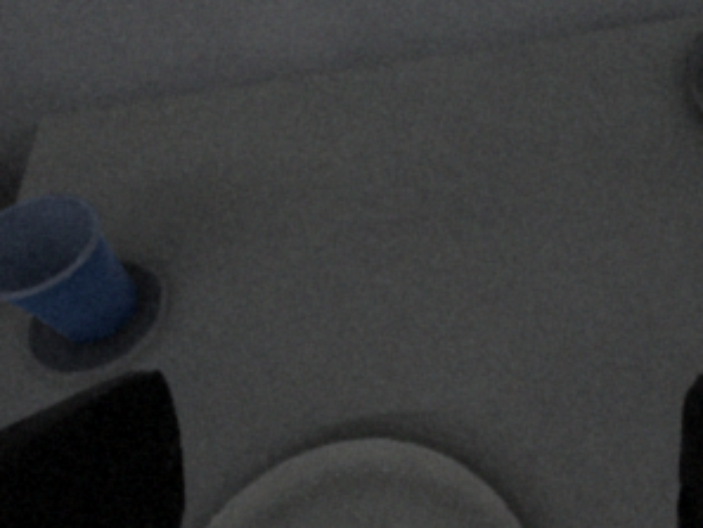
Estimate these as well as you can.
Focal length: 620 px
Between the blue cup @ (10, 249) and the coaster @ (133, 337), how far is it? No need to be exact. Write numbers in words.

eight centimetres

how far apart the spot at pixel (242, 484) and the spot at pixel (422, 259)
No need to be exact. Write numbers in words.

seventeen centimetres

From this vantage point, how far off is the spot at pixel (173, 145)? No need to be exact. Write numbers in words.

fifty-four centimetres

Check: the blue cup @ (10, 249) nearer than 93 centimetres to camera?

yep

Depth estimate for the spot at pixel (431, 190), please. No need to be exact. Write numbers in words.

forty-six centimetres

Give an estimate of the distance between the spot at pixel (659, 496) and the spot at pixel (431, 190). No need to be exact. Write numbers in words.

twenty-six centimetres

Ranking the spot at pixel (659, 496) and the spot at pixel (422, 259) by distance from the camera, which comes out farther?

the spot at pixel (422, 259)

